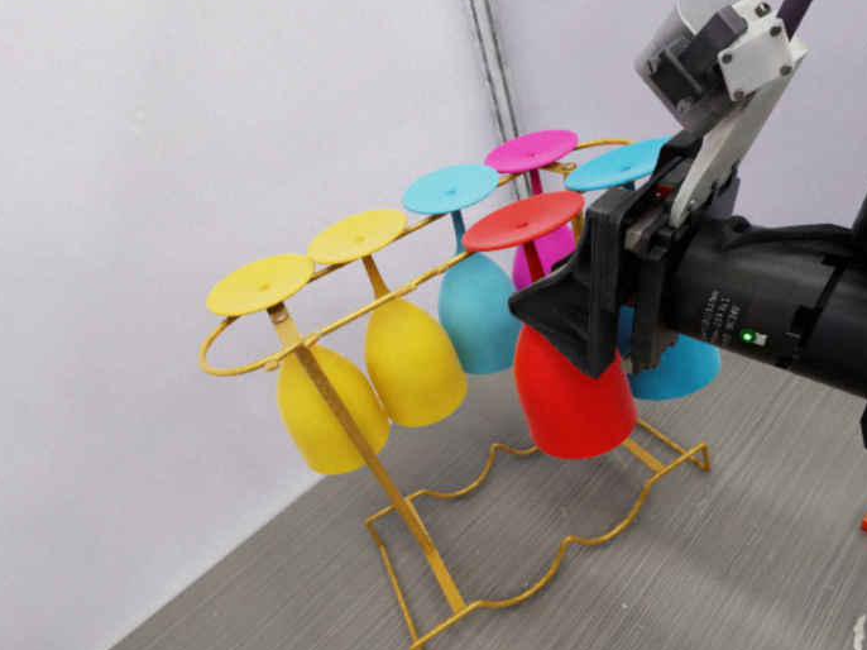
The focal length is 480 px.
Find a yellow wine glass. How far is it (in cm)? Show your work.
Position in the image: (408, 395)
Opposite edges: (370, 380), (452, 343)
Size in pixels = √((452 − 370)² + (380 − 343)²) = 90 px
Actual size ≈ 7.7 cm
Distance from the camera = focal length × actual size / size in pixels = 480 × 7.7 / 90 = 41.1 cm
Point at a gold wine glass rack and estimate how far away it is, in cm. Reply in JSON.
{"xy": [279, 320], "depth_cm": 29.1}
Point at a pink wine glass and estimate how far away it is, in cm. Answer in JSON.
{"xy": [523, 152], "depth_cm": 39.1}
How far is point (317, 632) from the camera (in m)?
0.493
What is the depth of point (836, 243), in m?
0.184
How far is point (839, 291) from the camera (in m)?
0.178
